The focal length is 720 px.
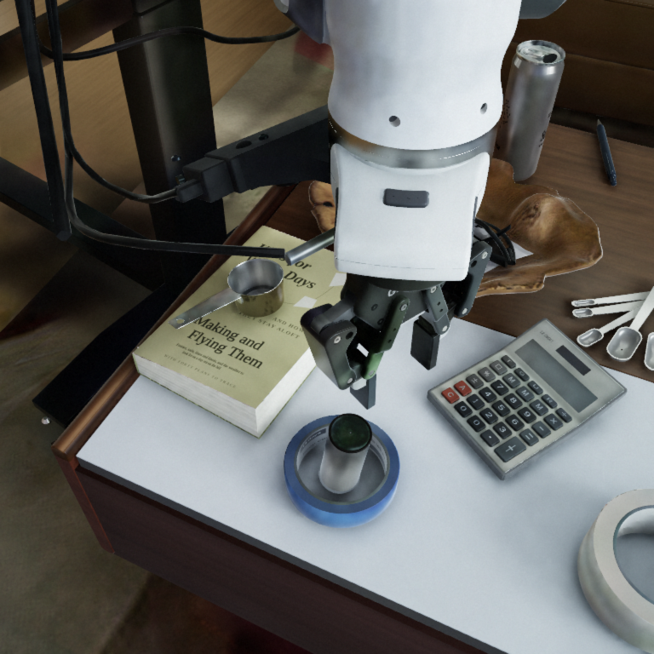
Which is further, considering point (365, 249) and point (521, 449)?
point (521, 449)

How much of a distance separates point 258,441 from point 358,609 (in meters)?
0.161

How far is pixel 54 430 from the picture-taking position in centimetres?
110.3

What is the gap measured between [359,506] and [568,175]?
53.8cm

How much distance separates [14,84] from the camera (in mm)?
1811

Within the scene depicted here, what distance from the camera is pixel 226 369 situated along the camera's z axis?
627mm

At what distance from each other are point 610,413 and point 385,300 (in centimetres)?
32.0

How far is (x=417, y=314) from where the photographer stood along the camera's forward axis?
0.473 meters

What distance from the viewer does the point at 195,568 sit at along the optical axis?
67.0 centimetres

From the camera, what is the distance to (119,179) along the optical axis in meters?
1.555

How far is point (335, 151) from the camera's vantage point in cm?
35.8

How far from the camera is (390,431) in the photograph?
0.635 meters

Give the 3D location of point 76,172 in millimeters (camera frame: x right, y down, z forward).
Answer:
(-548, -338, 1569)

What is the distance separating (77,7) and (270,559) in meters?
0.573

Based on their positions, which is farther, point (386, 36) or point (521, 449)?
point (521, 449)

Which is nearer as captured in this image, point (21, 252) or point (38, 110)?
point (38, 110)

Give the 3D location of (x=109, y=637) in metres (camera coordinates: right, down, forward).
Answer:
(-0.272, 0.389, 0.899)
